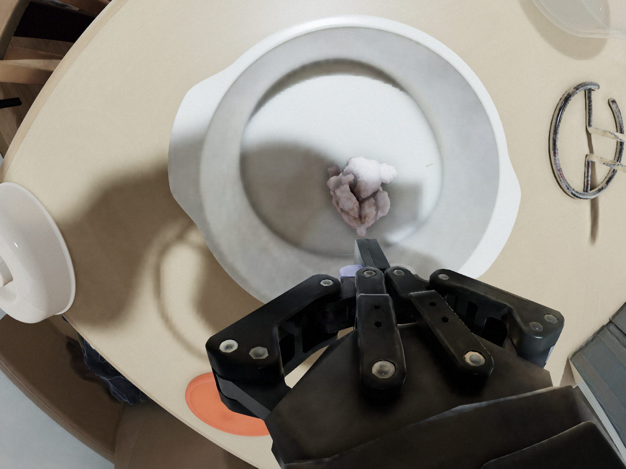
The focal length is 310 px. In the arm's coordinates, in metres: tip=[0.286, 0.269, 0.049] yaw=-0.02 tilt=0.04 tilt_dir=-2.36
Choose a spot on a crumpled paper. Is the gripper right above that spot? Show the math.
Crumpled paper: at (363, 195)
Spot straight below the gripper: (350, 209)
Error right in the picture: about 0.011 m
Error up in the picture: about 0.009 m
Picture right, in the arm's axes = (cos(yaw), sin(yaw)) = (cos(-0.02), sin(-0.02)) = (1.000, -0.020)
Picture up, in the arm's axes = (-sin(yaw), cos(yaw)) = (0.020, 1.000)
Move = error right * picture right + error up * picture up = 0.011 * (1.000, -0.020) + 0.009 * (0.020, 1.000) = (0.011, 0.009) m
Goal = tip + move = (0.286, 0.269) + (0.011, 0.009) = (0.297, 0.278) m
Distance to move = sqrt(0.011^2 + 0.009^2) = 0.014 m
Lined up (within 0.02 m)? 0.014 < 0.02, so yes
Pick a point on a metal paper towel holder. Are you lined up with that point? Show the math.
Metal paper towel holder: at (565, 99)
Spot straight below the gripper: (350, 209)
Error right in the picture: about 0.225 m
Error up in the picture: about 0.110 m
Picture right, in the arm's axes = (cos(yaw), sin(yaw)) = (cos(-0.02), sin(-0.02)) = (1.000, -0.020)
Picture up, in the arm's axes = (-sin(yaw), cos(yaw)) = (0.020, 1.000)
Move = error right * picture right + error up * picture up = 0.225 * (1.000, -0.020) + 0.110 * (0.020, 1.000) = (0.227, 0.105) m
Goal = tip + move = (0.286, 0.269) + (0.227, 0.105) = (0.513, 0.374) m
Distance to move = sqrt(0.227^2 + 0.105^2) = 0.250 m
Lined up (within 0.02 m)? 0.250 >= 0.02, so no
